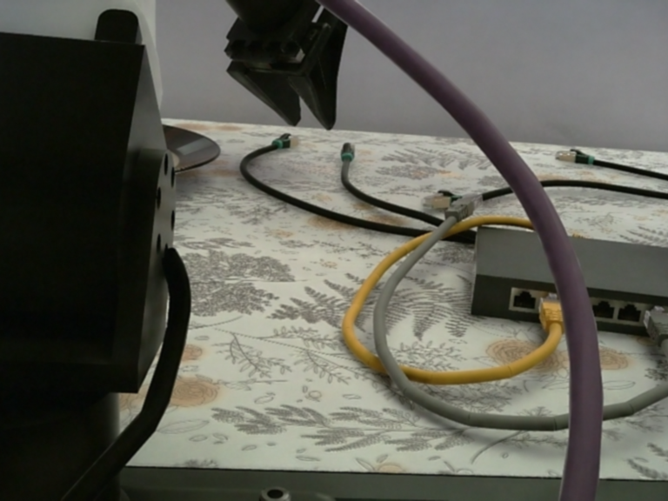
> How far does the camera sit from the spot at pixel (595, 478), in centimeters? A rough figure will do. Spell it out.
Seventeen centimetres.
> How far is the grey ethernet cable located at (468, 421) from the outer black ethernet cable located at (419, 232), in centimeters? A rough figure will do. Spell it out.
Twenty-seven centimetres.
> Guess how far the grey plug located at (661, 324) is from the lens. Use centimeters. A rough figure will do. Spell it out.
Forty-six centimetres.
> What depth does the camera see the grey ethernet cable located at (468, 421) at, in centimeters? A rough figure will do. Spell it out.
Thirty-seven centimetres.
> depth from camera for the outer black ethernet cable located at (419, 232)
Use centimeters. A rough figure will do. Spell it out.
Sixty-three centimetres.
